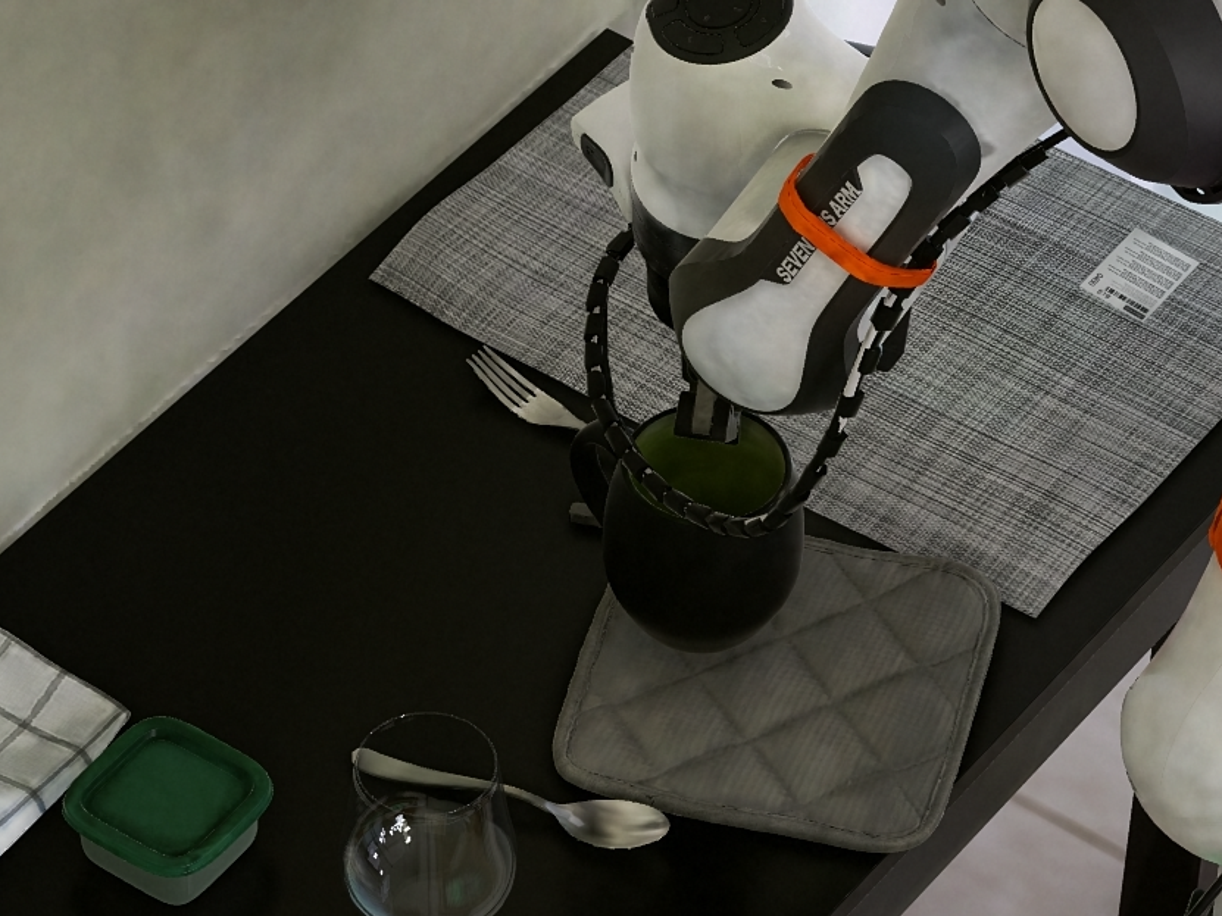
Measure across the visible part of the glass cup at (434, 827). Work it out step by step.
Actual size ≈ 8.4 cm
Edges: (342, 827), (512, 827)
Apparent size = 512 - 342 = 170 px
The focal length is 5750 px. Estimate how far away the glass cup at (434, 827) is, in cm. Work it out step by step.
Distance from the camera = focal length · actual size / apparent size = 5750 · 8.4 / 170 = 284.1 cm
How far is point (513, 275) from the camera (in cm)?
323.2
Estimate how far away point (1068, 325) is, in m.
3.212
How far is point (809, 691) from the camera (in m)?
3.002
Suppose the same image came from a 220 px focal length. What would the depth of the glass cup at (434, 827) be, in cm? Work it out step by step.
Distance from the camera = focal length · actual size / apparent size = 220 · 8.4 / 170 = 10.9 cm
